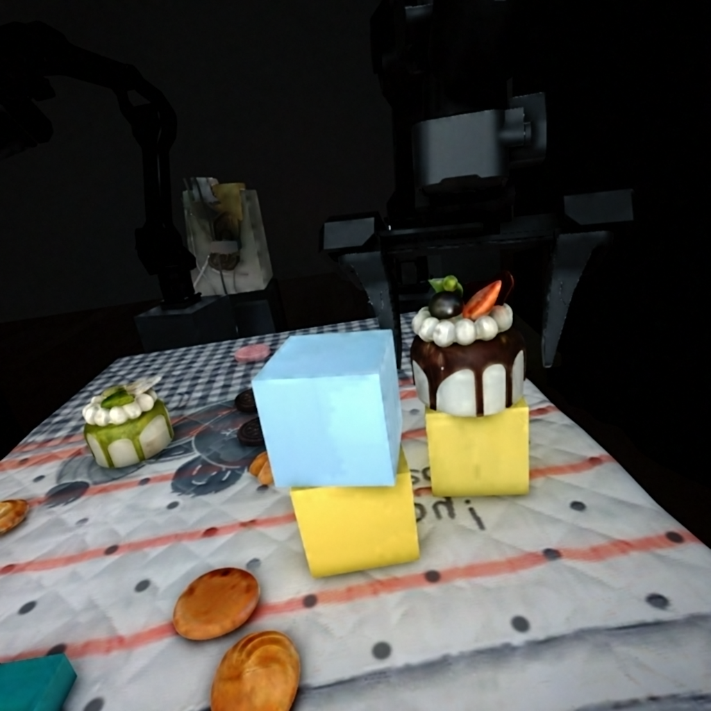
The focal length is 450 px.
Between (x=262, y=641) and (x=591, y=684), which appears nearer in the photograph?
(x=591, y=684)

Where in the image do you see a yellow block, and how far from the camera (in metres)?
[494, 456], 0.277 metres

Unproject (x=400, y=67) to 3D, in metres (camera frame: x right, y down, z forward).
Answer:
(0.053, -0.338, 0.533)

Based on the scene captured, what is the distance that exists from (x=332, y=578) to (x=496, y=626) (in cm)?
8.5

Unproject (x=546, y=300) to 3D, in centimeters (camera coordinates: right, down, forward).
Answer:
(11.7, -3.4, 27.8)

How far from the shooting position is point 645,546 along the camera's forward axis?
9.31 inches

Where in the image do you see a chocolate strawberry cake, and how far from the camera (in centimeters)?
(459, 332), 24.9 centimeters

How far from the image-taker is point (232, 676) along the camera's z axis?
19.1cm

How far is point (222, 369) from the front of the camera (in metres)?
0.555

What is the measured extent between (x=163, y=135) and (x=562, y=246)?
2.899 ft

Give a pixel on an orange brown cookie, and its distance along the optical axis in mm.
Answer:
[228, 589], 241 mm

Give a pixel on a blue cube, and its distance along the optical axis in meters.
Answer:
(344,442), 0.214 meters

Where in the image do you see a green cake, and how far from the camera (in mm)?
(123, 430), 370 mm

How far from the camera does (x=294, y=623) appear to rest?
0.223 m

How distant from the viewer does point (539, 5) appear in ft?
0.731

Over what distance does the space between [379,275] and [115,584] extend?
0.241m

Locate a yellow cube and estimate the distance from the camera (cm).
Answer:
(369, 536), 24.0 cm

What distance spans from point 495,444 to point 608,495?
7.5 centimetres

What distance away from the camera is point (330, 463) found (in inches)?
8.67

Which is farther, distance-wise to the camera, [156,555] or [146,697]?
[156,555]

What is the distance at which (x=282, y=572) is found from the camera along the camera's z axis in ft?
0.833

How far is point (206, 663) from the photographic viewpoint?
21.1 centimetres

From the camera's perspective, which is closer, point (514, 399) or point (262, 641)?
point (262, 641)
